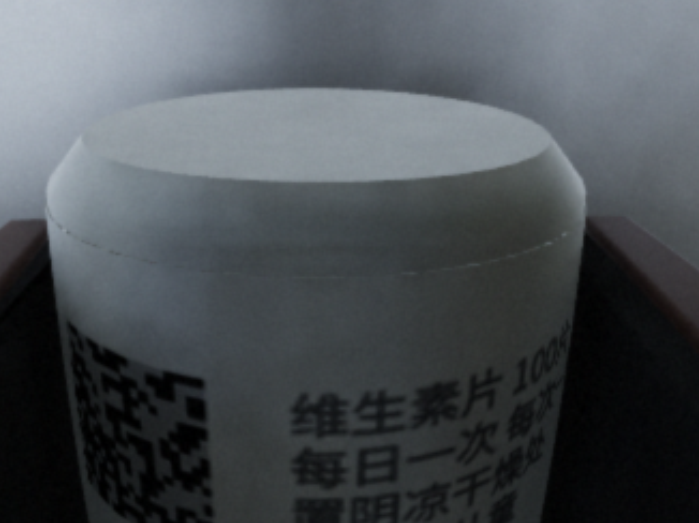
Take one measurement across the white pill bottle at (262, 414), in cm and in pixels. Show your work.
Actual size ≈ 3.1 cm
Endpoints: (70, 414), (559, 414)
Apparent size = 559 − 70 = 489 px
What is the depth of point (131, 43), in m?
0.083
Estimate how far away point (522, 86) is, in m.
0.084
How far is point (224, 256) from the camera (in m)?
0.040
